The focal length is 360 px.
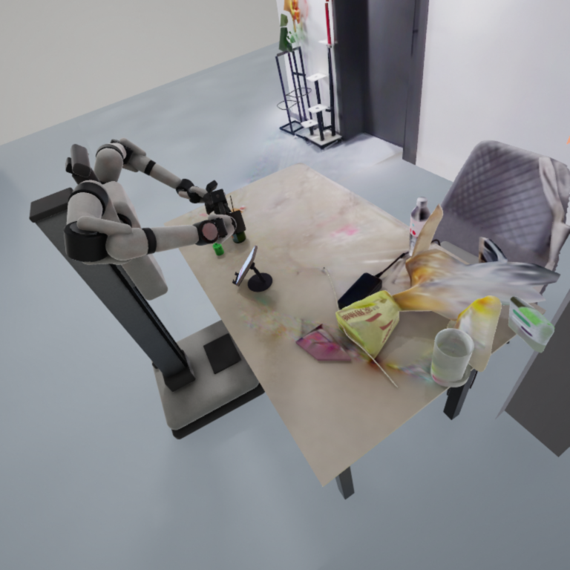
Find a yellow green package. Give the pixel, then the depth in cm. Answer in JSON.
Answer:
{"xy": [379, 321], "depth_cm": 106.3}

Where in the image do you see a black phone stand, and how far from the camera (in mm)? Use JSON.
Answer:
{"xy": [257, 283], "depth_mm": 1356}

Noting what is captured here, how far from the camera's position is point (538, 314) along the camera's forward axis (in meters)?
0.916

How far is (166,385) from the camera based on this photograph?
169.7cm

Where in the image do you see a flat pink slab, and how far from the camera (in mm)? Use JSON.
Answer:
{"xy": [317, 338], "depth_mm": 1130}

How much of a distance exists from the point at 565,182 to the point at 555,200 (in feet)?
0.226

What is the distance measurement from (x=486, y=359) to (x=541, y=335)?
0.161 m

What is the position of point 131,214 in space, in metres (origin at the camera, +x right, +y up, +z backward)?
(-0.482, 0.221, -1.125)

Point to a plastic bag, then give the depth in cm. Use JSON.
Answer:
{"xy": [433, 271], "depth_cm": 112.9}

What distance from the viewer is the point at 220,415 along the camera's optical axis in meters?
1.752

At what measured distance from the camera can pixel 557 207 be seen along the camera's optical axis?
1350mm

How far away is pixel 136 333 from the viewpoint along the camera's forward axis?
1.464m

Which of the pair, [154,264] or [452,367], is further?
[154,264]

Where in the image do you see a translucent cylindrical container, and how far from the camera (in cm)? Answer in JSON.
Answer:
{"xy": [457, 345], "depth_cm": 93.9}

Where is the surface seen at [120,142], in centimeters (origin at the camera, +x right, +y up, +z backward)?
(-65.4, 56.5, -142.3)

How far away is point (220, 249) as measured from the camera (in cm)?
150.4

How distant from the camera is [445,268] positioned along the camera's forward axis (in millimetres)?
1115

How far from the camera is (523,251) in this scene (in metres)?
1.485

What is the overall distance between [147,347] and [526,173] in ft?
5.593

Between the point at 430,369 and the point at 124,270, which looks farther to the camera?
the point at 124,270

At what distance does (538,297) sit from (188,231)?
95.1 centimetres

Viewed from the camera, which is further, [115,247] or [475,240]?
[475,240]
